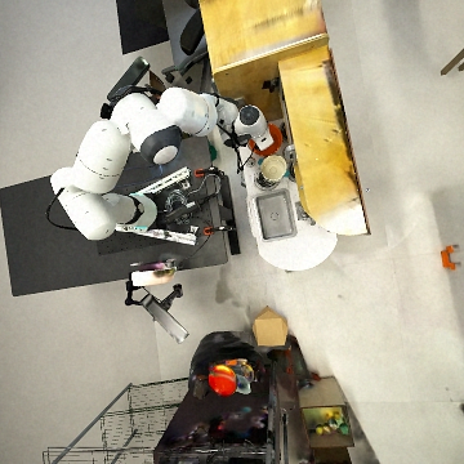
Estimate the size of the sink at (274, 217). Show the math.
True size: about 25.4 cm
Edges: (270, 191), (279, 239)
Apparent size = sqrt((279 - 270)^2 + (239 - 191)^2) = 49 px
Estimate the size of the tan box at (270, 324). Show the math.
True size: about 23.8 cm
Edges: (266, 346), (273, 310)
Apparent size = sqrt((273 - 266)^2 + (346 - 310)^2) = 37 px
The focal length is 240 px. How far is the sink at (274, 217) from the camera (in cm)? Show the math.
Distance from the camera = focal length * true size / apparent size = 240 * 25.4 / 49 = 124.4 cm
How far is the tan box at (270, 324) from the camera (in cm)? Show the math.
Distance from the camera = focal length * true size / apparent size = 240 * 23.8 / 37 = 154.4 cm
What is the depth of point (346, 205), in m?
0.755
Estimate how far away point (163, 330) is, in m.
1.942
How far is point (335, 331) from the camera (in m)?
1.685
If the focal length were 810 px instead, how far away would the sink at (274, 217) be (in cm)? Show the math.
Distance from the camera = focal length * true size / apparent size = 810 * 25.4 / 49 = 419.9 cm
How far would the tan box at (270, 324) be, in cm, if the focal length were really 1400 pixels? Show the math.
Distance from the camera = focal length * true size / apparent size = 1400 * 23.8 / 37 = 900.5 cm
